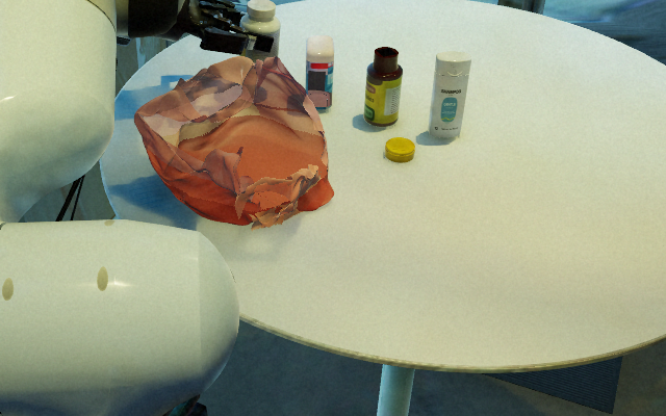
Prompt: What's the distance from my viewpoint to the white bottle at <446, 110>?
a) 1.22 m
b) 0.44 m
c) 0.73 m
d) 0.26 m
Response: a

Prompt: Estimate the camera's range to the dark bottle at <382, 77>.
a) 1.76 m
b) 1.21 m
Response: b

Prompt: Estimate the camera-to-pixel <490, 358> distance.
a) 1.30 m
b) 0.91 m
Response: b

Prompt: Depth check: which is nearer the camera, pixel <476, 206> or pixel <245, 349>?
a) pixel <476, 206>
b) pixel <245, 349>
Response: a

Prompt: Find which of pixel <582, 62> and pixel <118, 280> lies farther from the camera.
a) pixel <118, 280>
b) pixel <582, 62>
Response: b

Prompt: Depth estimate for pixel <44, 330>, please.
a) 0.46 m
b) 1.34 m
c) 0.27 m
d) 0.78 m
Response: a

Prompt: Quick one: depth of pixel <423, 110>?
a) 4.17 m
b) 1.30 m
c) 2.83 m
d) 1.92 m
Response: b

